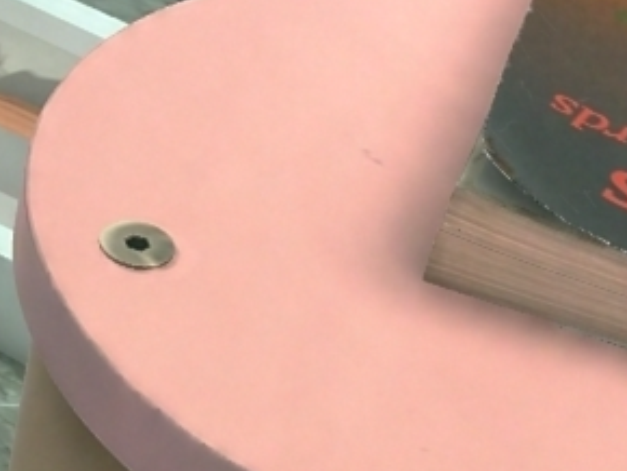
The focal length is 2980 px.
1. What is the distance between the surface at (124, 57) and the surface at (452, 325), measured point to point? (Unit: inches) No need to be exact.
4 inches
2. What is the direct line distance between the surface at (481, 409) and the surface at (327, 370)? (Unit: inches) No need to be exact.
1 inch
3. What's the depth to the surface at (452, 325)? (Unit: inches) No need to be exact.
20 inches
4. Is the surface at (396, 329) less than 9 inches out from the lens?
No
